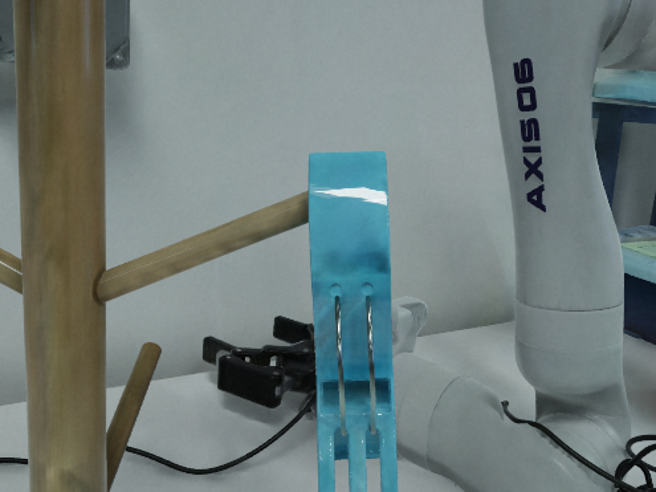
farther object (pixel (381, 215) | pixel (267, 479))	Pixel (267, 479)
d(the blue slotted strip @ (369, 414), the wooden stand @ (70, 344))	8.9 cm
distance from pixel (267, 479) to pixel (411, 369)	13.3 cm
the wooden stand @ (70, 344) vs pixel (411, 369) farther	Pixel (411, 369)
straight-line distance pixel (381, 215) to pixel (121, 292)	8.1 cm
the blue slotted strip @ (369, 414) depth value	19.8 cm
